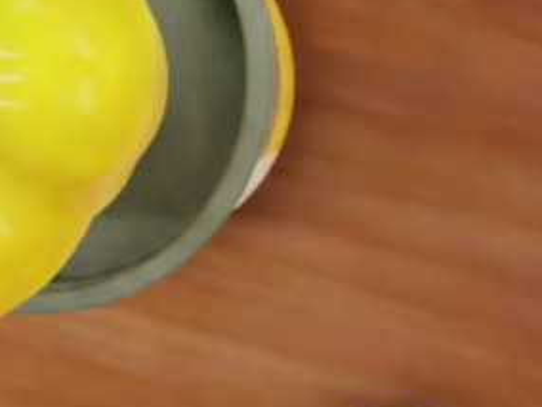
1. The spot at (537, 255) nearer to the lens than the spot at (16, 85)? Reply YES or NO.
NO
2. depth from camera for the spot at (392, 155)
Give it in cm. Tell me briefly.
18.7 centimetres from the camera.
3. Guess how far the spot at (516, 167) is from the lens. Give it in cm. Tell me briefly.
Roughly 18.4 centimetres from the viewpoint.
4. How far into the scene is the spot at (518, 331), counting from the camera (cm)? Tell me briefly.
About 18.7 centimetres from the camera.
5. From where this photo was taken, how far away is the spot at (352, 192) (cm)? Tell me briefly.
Maybe 18.8 centimetres.
6. What's the camera's distance to the spot at (371, 64) (cm)? Tell me briefly.
18.5 centimetres or so.
7. I'm wondering how far the spot at (518, 331) is from the spot at (392, 155). Give it in cm. Tell me briefly.
I'd say 4.2 centimetres.
